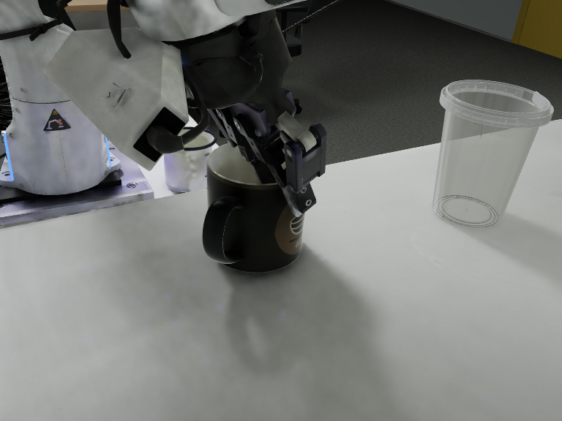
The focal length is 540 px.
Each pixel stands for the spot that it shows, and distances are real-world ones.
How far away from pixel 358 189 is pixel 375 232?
0.090 meters

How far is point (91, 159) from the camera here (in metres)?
0.839

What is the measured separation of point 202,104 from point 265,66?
0.064 metres

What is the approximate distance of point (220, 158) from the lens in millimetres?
490

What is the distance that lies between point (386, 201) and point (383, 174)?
68 millimetres

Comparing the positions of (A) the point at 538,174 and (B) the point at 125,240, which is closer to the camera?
(B) the point at 125,240

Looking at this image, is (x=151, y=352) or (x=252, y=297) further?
(x=252, y=297)

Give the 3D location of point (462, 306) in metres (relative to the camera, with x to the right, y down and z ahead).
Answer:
(0.153, 0.081, 0.453)

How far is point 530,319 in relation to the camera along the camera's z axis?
445 mm

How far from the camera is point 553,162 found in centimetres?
71.8

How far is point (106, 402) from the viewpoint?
0.351 m

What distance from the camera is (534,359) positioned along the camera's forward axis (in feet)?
1.331

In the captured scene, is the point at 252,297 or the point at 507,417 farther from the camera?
the point at 252,297

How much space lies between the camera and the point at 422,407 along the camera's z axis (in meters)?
0.361

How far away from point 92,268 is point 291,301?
17.6 centimetres

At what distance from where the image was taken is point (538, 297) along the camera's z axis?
1.540ft

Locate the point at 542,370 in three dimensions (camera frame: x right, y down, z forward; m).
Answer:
(0.193, 0.118, 0.397)
